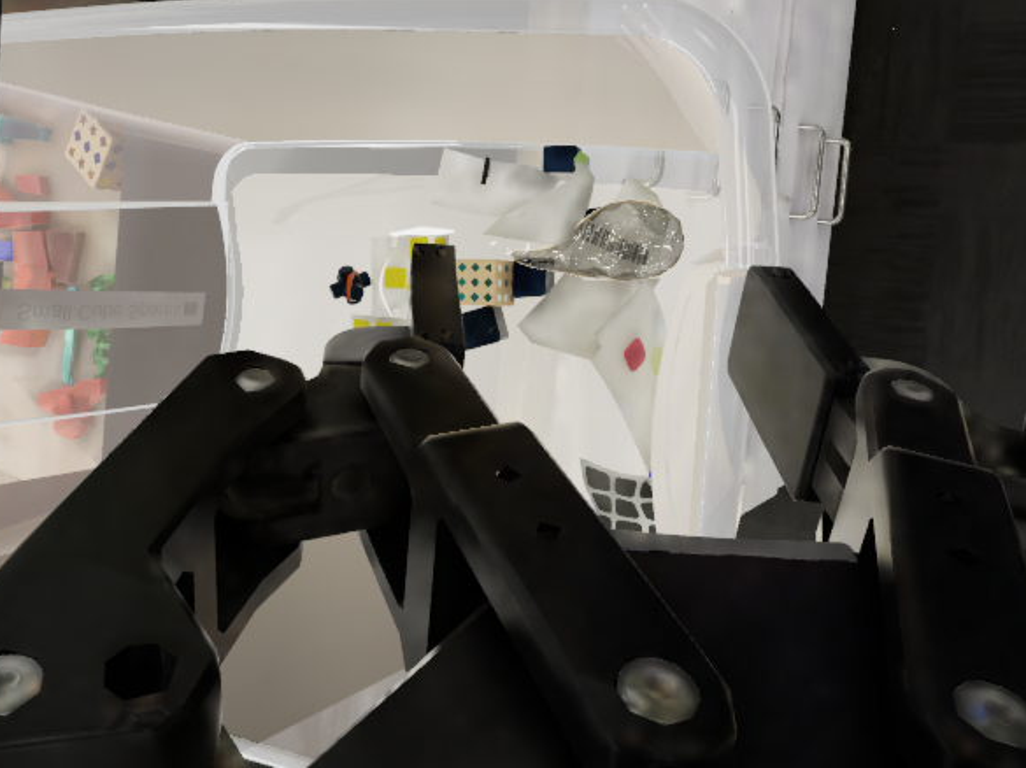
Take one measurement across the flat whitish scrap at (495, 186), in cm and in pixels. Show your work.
Physical size ~ 3.6 cm
Endpoints: (489, 215), (501, 161)
Apparent size = sqrt((501 - 489)**2 + (215 - 161)**2) = 55 px
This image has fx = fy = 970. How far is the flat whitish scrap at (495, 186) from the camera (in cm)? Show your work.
Depth = focal length * physical size / apparent size = 970 * 3.6 / 55 = 63.5 cm
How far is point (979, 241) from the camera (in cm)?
124.7
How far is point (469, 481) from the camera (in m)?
0.09
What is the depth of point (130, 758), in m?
0.07
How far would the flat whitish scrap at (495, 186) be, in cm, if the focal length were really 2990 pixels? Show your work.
Depth = focal length * physical size / apparent size = 2990 * 3.6 / 55 = 195.7 cm
